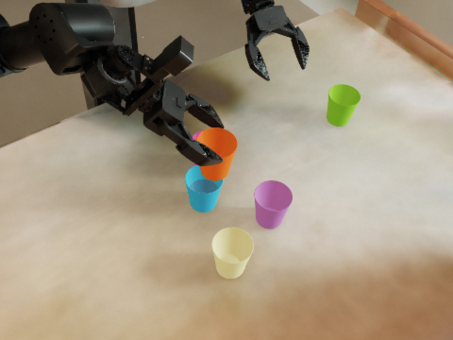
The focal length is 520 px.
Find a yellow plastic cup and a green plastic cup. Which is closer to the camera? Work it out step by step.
Yellow plastic cup: pixel (233, 252), depth: about 105.0 cm
Green plastic cup: pixel (337, 105), depth: about 124.8 cm
Comparison: 105.0 < 124.8
Closer: yellow plastic cup
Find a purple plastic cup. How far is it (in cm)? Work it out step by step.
Position in the image: (279, 199)
Opposite edges: (273, 180), (273, 228)
Apparent size = 228 - 180 = 48 px
Actual size: about 10.0 cm
Distance from the camera = focal length * actual size / apparent size = 520 * 10.0 / 48 = 108.3 cm
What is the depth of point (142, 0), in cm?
103.6
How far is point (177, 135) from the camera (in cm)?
88.8
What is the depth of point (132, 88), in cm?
150.8
